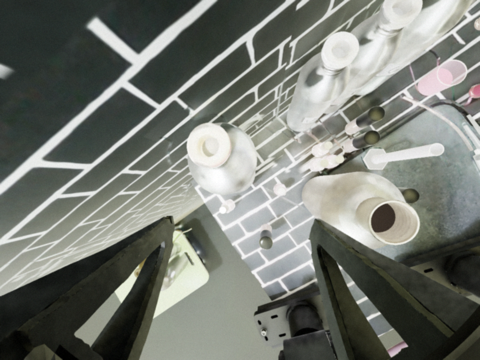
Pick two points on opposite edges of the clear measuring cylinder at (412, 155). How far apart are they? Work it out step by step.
Physical size: about 13.0 cm
Edges: (363, 160), (442, 153)
Size in the image = sqrt((442 - 363)^2 + (160 - 153)^2) = 79 px
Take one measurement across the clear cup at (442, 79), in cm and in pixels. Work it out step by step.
Physical size: about 4.1 cm
Edges: (437, 68), (447, 88)
Size in the image = sqrt((447 - 437)^2 + (88 - 68)^2) = 22 px
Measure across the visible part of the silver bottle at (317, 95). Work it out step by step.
Physical size: about 5.7 cm
Edges: (295, 85), (333, 102)
Size in the image = sqrt((333 - 295)^2 + (102 - 85)^2) = 42 px
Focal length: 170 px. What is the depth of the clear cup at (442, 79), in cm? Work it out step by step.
Depth = focal length * physical size / size in the image = 170 * 4.1 / 22 = 31.7 cm
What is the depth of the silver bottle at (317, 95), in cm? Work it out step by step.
Depth = focal length * physical size / size in the image = 170 * 5.7 / 42 = 23.1 cm
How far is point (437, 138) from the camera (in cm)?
34.1
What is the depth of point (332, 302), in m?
0.076
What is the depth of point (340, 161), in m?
0.312
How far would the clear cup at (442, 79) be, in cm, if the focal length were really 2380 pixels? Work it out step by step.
Depth = focal length * physical size / size in the image = 2380 * 4.1 / 22 = 443.5 cm
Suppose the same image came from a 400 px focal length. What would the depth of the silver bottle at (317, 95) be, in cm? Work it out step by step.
Depth = focal length * physical size / size in the image = 400 * 5.7 / 42 = 54.3 cm
